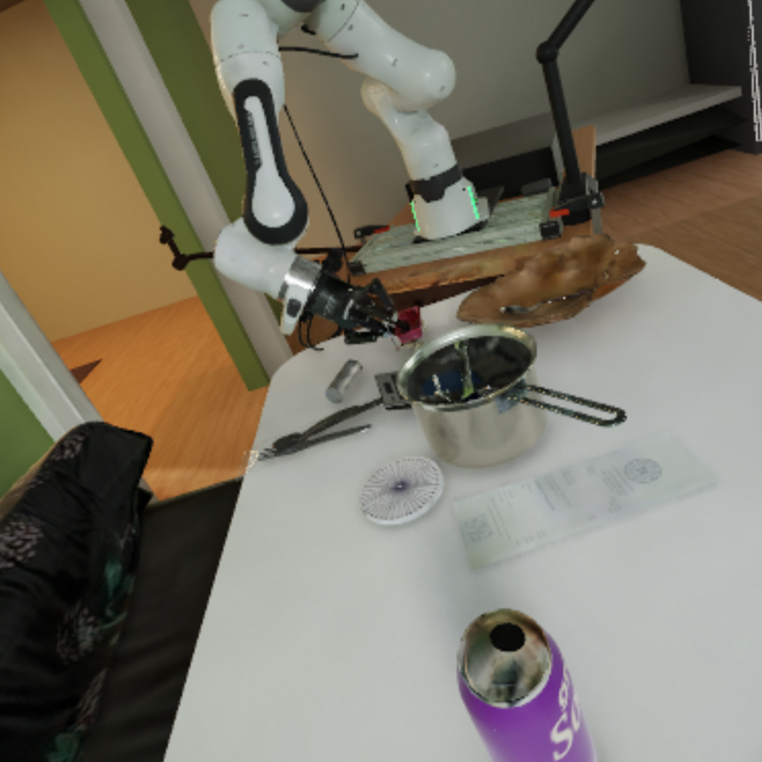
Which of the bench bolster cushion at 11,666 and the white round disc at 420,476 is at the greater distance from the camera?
The bench bolster cushion
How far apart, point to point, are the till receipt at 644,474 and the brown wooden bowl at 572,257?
49.4 cm
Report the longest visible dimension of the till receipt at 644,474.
24.5 cm
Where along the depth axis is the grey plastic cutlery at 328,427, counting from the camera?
79.7 cm
